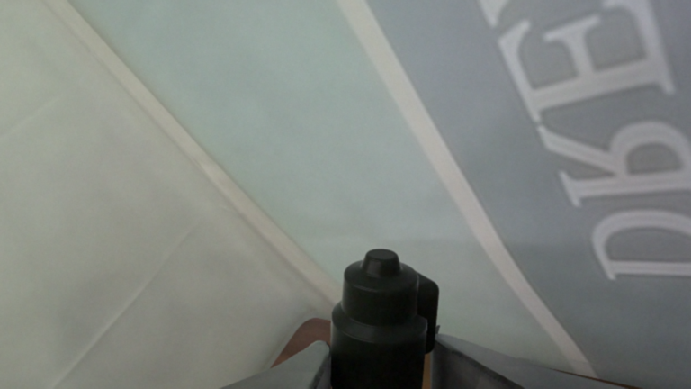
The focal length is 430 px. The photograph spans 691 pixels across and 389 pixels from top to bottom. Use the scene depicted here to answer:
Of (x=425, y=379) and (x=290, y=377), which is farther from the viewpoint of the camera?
(x=425, y=379)

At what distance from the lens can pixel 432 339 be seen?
8.7 centimetres

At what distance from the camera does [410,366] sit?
0.080 metres

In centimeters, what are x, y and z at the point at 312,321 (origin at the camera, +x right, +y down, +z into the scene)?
(-3.9, 15.1, 51.5)

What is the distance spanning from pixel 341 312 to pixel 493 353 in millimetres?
28

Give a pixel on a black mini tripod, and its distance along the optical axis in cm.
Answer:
(379, 289), 7.7 cm

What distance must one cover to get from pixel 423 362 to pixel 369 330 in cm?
1.5

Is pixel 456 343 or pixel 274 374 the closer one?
pixel 274 374

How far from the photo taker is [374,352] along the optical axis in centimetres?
7.7

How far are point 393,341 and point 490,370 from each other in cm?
1.9

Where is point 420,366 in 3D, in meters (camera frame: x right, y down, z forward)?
(0.014, 0.033, 0.083)

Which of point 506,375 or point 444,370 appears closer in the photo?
point 506,375

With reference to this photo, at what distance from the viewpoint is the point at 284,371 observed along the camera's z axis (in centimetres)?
6.5

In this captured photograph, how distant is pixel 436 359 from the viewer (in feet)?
0.299

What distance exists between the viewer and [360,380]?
8.0cm

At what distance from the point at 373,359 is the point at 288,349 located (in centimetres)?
45.5

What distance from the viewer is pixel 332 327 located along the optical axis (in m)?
0.084

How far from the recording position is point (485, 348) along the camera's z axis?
0.261 feet
